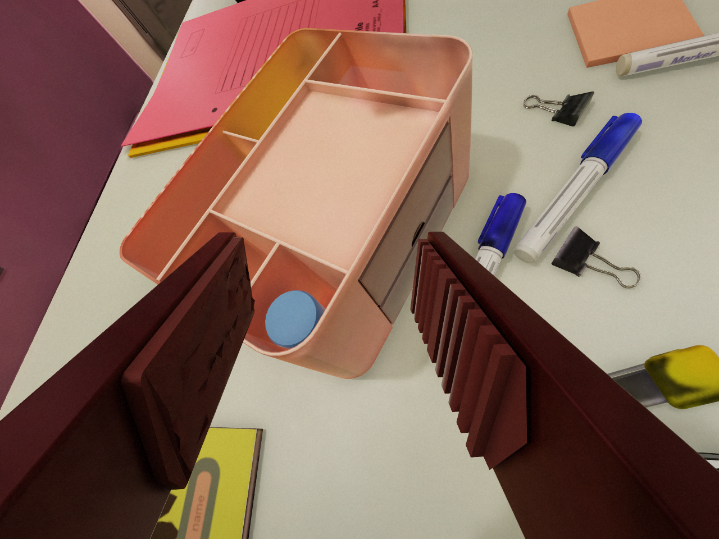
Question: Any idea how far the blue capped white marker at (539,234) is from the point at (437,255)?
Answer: 16.3 cm

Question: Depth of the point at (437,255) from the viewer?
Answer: 6.5 cm

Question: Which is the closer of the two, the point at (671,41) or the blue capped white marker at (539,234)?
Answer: the blue capped white marker at (539,234)

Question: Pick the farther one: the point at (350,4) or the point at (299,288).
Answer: the point at (350,4)

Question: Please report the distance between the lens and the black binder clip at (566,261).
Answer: 19.1 cm

